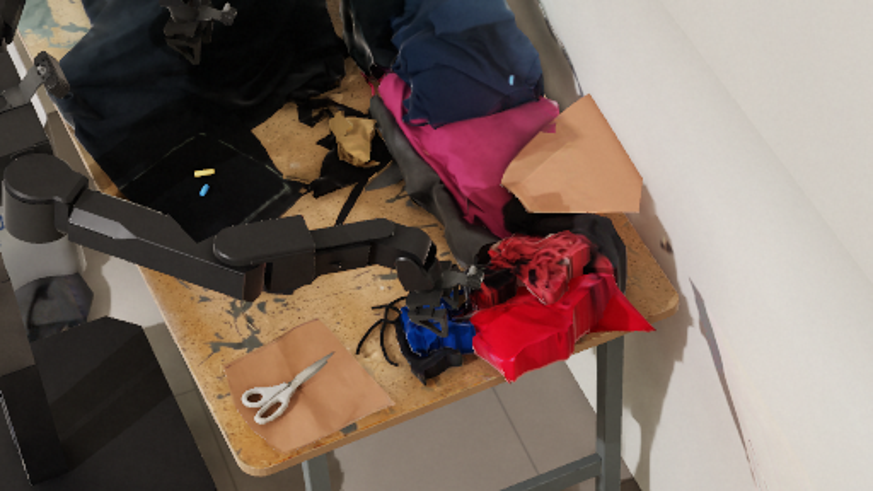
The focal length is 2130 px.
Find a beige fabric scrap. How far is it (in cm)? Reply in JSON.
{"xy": [353, 128], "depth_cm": 418.4}
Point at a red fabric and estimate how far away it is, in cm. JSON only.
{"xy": [519, 352], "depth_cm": 375.9}
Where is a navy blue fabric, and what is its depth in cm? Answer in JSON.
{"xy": [468, 57], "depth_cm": 410.6}
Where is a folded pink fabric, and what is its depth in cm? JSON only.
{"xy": [454, 147], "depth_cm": 405.5}
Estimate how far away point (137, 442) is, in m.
4.431
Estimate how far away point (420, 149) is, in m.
4.105
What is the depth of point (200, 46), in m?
4.191
